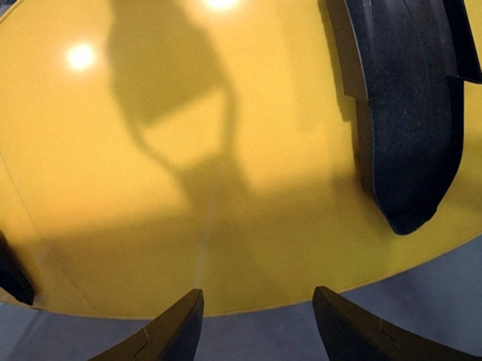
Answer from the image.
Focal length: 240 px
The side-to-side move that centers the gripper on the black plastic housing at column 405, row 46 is 14.4 centimeters to the right.
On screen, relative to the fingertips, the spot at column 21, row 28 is higher.
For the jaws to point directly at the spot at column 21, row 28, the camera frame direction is up.
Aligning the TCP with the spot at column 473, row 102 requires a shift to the right.
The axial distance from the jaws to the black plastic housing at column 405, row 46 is 12.0 centimeters.
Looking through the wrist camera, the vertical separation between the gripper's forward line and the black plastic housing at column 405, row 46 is 14.3 centimeters up.
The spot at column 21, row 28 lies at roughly 15.8 centimeters from the camera.
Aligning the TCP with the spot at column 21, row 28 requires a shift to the left.
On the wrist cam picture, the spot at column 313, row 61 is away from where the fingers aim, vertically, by 11.5 centimeters up.
